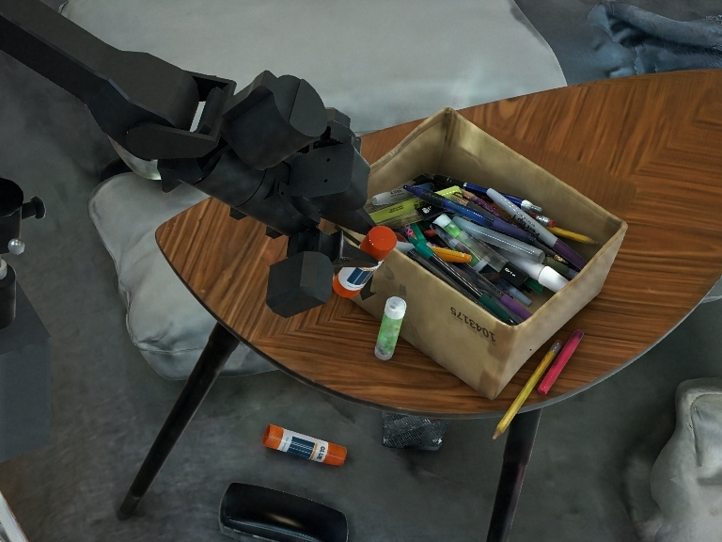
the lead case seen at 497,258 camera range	168 cm
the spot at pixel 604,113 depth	191 cm
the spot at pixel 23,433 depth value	167 cm
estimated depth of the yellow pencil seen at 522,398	160 cm
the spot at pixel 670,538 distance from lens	207 cm
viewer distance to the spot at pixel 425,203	170 cm
